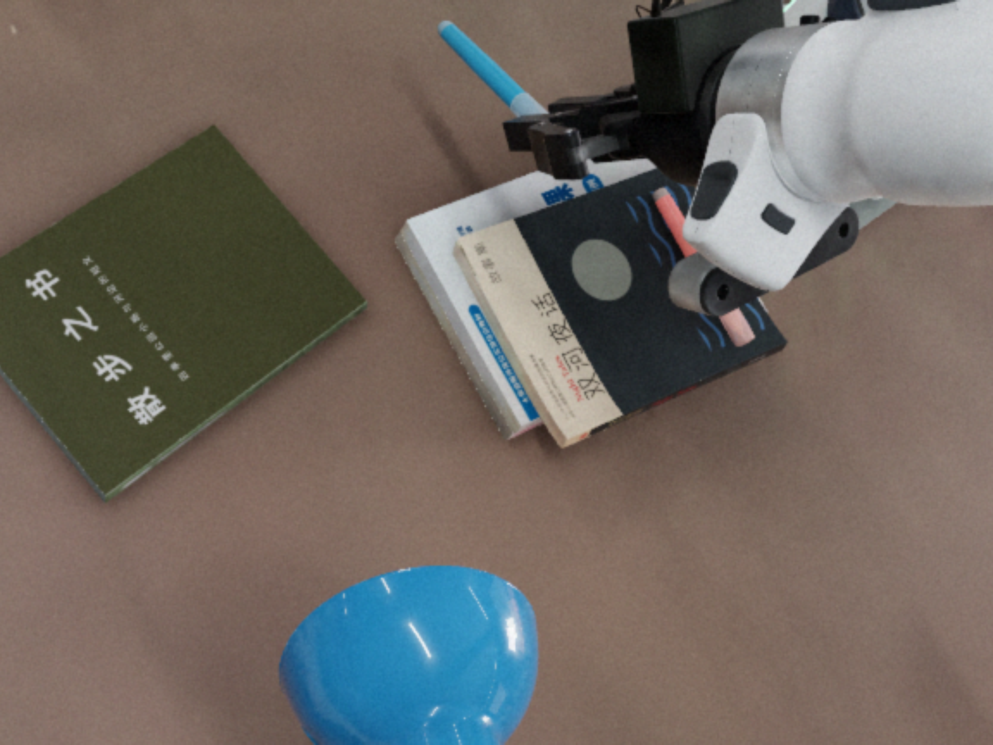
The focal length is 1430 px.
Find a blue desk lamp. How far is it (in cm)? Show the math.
Location: (464, 675)
Opposite edges: (283, 655), (537, 655)
Apparent size = 537 − 283 = 254 px
True size ≈ 10.7 cm
Depth = focal length × true size / apparent size = 1430 × 10.7 / 254 = 60.2 cm
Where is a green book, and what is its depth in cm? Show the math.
Location: (218, 309)
Opposite edges: (82, 206), (232, 406)
Apparent size = √((232 − 82)² + (406 − 206)²) = 250 px
True size ≈ 17.4 cm
Depth = focal length × true size / apparent size = 1430 × 17.4 / 250 = 99.5 cm
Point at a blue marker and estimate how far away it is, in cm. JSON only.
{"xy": [454, 35], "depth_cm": 96.4}
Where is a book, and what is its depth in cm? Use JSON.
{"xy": [476, 381], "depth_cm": 102.8}
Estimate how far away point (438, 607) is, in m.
0.580
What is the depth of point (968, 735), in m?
1.045
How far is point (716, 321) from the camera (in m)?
1.056
